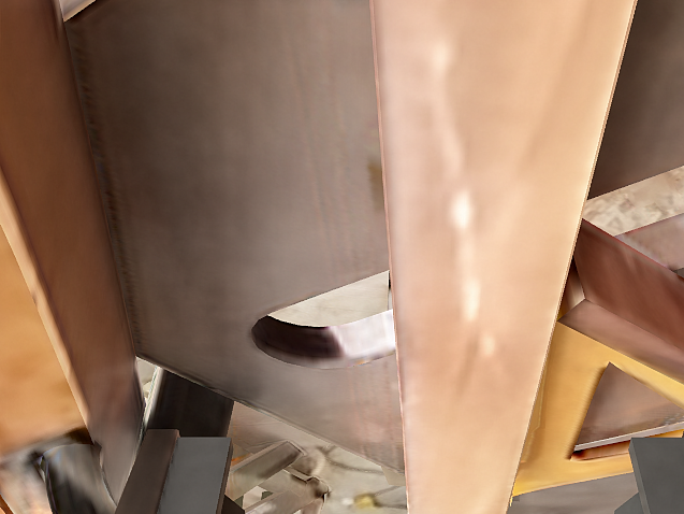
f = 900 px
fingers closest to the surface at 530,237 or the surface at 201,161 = surface at 530,237
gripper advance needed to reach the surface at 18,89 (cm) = 4.1
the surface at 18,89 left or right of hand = left
